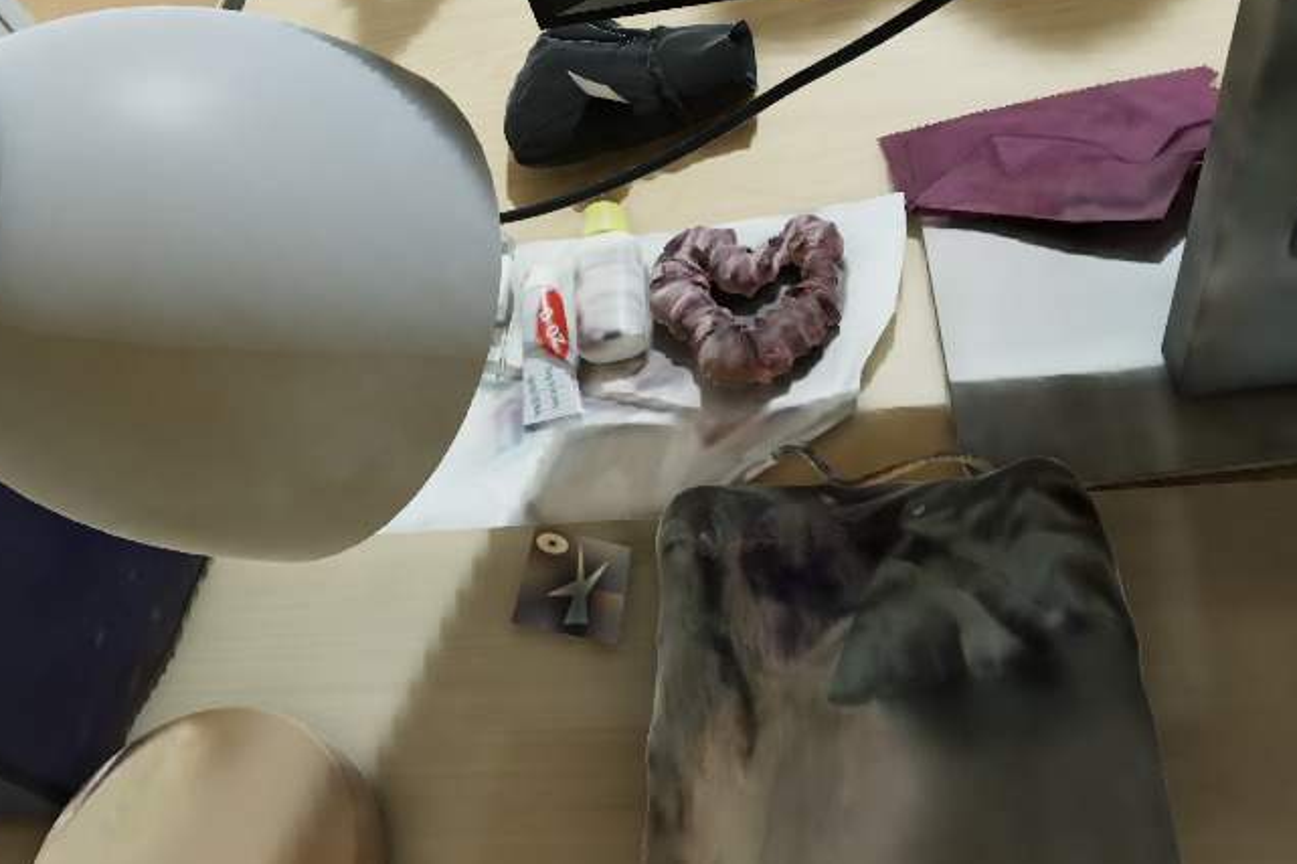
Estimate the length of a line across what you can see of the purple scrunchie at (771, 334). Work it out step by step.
True span ≈ 8.8 cm
Opposite edges: (651, 314), (837, 292)
Span in pixels = sqrt((837 - 651)^2 + (314 - 292)^2) = 187 px
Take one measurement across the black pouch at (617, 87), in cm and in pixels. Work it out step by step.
True span ≈ 14.0 cm
Opposite edges: (506, 105), (756, 65)
Span in pixels = sqrt((756 - 506)^2 + (105 - 65)^2) = 253 px
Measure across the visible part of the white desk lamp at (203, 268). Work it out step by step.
True span ≈ 10.6 cm
Opposite edges: (203, 8), (203, 554)
Span in pixels = 554 - 8 = 546 px
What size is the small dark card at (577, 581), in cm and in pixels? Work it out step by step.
True span ≈ 4.2 cm
Opposite edges: (564, 633), (588, 538)
Span in pixels = sqrt((588 - 564)^2 + (633 - 538)^2) = 98 px
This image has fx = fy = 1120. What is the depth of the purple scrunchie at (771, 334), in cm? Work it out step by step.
Distance from the camera = focal length * true span / span in pixels = 1120 * 8.8 / 187 = 52.7 cm
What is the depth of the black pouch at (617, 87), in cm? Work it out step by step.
Distance from the camera = focal length * true span / span in pixels = 1120 * 14.0 / 253 = 62.0 cm
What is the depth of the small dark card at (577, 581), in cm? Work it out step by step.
Distance from the camera = focal length * true span / span in pixels = 1120 * 4.2 / 98 = 48.0 cm
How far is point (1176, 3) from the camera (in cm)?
59.8
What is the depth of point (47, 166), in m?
0.185
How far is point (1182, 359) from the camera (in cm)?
44.3
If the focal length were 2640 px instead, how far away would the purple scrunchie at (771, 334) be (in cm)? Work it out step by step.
Distance from the camera = focal length * true span / span in pixels = 2640 * 8.8 / 187 = 124.2 cm
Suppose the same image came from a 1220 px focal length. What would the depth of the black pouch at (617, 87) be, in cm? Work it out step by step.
Distance from the camera = focal length * true span / span in pixels = 1220 * 14.0 / 253 = 67.5 cm
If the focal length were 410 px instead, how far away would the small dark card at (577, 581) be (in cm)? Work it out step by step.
Distance from the camera = focal length * true span / span in pixels = 410 * 4.2 / 98 = 17.6 cm
